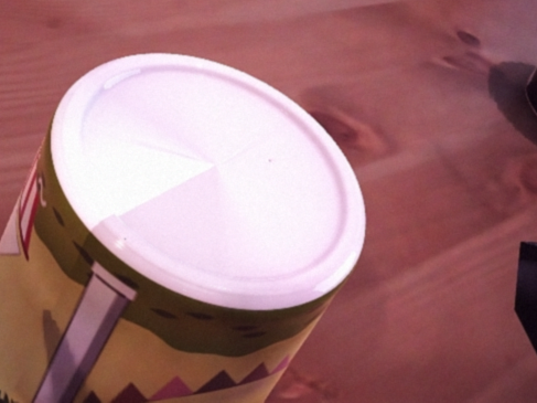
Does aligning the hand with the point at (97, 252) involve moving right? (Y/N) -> N.
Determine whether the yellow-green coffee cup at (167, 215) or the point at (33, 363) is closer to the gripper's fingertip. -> The yellow-green coffee cup at (167, 215).
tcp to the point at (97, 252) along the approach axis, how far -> 2.6 cm.
